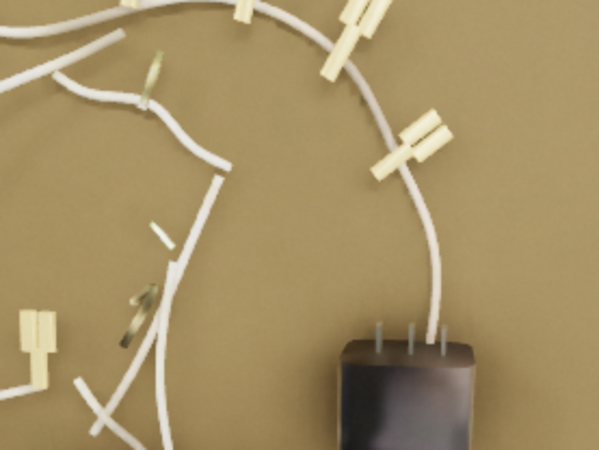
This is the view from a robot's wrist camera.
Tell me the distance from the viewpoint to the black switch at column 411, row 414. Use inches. Estimated at 5.0 in.
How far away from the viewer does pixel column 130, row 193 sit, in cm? Close to 16.0 cm.
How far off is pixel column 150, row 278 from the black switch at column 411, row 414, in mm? It's about 69 mm.
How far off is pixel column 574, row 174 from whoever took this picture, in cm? It's roughly 13.8 cm from the lens.
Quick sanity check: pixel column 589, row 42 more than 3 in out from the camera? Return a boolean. True
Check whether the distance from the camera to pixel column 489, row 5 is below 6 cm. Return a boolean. False
